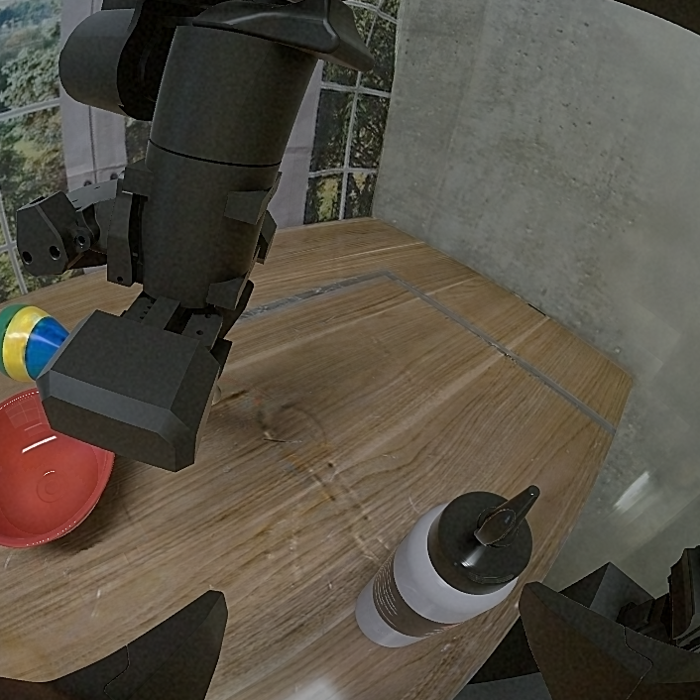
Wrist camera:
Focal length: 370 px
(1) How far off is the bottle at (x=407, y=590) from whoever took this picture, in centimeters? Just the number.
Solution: 15.3
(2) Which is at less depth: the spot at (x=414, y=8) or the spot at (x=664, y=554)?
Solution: spot at (x=664, y=554)
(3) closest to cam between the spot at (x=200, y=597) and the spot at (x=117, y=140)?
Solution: spot at (x=200, y=597)
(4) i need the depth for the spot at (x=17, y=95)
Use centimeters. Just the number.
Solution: 27.9
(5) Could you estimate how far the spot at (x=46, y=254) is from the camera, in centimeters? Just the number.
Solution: 11.2
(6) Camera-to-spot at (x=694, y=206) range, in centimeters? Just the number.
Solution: 40.2
